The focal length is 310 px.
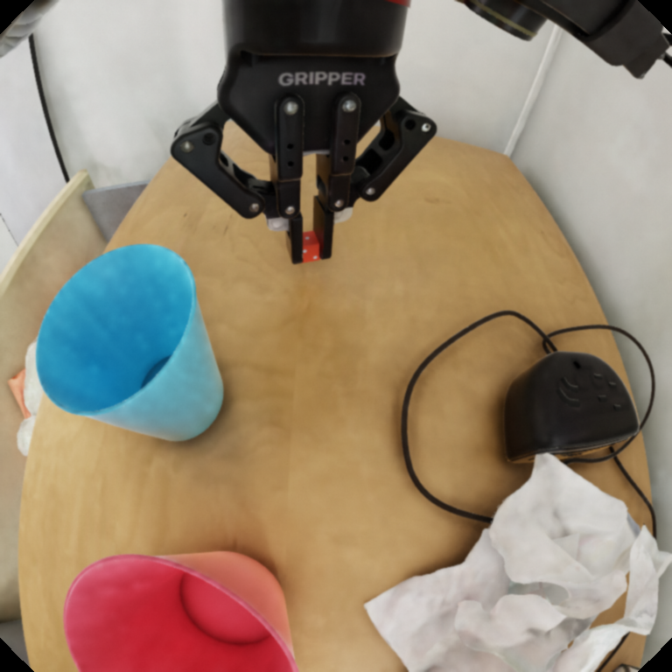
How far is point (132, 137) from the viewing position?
0.429m

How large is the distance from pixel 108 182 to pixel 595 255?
0.901 m

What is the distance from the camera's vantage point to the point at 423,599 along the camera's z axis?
112 mm

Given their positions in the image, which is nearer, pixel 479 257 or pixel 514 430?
pixel 514 430

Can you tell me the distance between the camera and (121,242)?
0.224m

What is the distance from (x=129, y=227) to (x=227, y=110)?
0.655 feet

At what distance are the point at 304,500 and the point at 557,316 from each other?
244 mm

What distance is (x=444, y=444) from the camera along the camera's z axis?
6.42 inches

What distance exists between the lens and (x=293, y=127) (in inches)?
4.32

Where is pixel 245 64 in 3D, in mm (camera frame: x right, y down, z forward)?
(-35, -105, 84)

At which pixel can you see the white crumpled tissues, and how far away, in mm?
[556, 519], 119 mm

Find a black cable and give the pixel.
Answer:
[466, 515]

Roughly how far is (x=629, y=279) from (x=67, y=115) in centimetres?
94.9

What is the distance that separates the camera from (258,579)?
0.089 metres

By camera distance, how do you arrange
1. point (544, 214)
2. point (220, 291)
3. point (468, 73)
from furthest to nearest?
1. point (468, 73)
2. point (544, 214)
3. point (220, 291)

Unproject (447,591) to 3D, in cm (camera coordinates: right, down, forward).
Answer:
(5.7, 13.0, 11.3)

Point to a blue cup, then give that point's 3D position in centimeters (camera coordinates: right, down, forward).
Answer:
(133, 322), at (-10.9, -0.7, 14.3)

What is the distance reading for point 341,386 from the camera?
0.177 meters

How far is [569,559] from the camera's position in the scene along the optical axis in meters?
0.088

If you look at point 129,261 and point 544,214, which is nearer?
point 129,261
